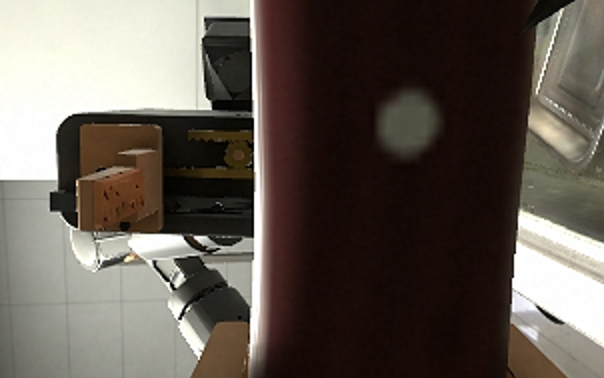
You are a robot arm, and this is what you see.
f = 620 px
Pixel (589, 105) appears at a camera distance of 725 mm.
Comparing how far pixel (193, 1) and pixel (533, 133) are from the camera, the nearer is pixel (533, 133).
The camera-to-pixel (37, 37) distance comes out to 1227 mm.
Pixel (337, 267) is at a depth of 54 mm.
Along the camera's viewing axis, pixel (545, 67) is 809 mm out.
